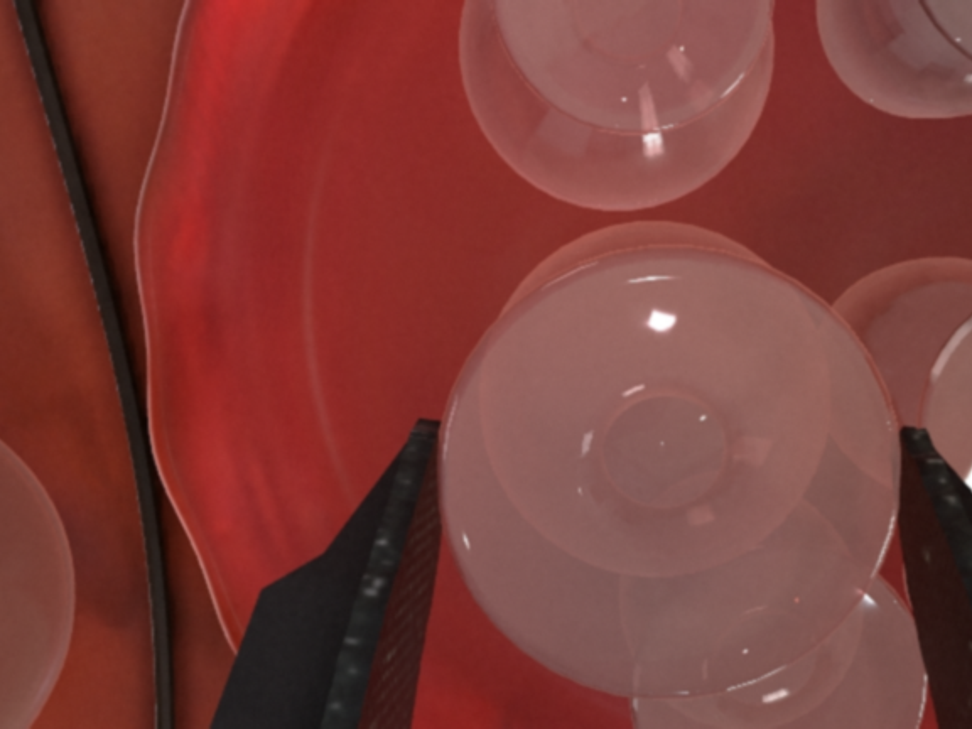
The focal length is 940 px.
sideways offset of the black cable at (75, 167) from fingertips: left by 157 mm
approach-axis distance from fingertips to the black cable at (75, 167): 138 mm
